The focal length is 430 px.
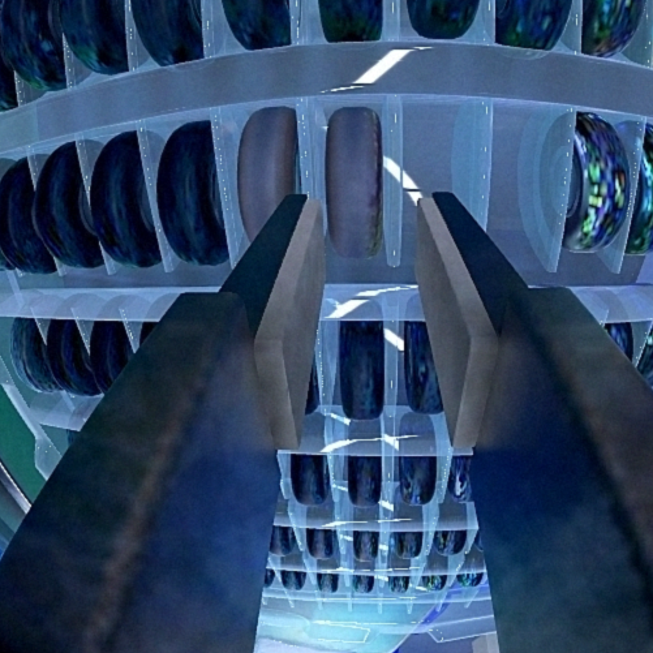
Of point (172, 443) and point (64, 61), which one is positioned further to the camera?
point (64, 61)

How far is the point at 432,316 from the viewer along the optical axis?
67 mm

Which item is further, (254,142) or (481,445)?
(254,142)

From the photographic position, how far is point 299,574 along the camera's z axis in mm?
241

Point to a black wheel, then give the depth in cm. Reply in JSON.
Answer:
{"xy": [362, 223], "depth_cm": 10.0}

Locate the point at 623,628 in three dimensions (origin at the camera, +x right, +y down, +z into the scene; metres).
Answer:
(0.015, 0.017, 0.015)

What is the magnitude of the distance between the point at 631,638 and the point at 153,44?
122 millimetres

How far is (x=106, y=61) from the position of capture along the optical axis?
0.087 meters

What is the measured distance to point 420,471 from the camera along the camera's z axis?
16.3 cm

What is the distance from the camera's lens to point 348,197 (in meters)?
0.096

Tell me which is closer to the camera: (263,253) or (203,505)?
(203,505)

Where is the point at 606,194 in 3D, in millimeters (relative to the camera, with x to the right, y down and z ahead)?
(72, -32, 89)

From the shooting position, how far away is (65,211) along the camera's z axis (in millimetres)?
107

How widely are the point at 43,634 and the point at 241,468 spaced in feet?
0.082

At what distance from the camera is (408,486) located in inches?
6.51

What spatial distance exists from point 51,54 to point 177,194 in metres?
0.060

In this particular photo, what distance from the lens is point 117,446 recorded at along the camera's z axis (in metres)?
0.024

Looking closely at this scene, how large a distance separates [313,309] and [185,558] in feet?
0.160
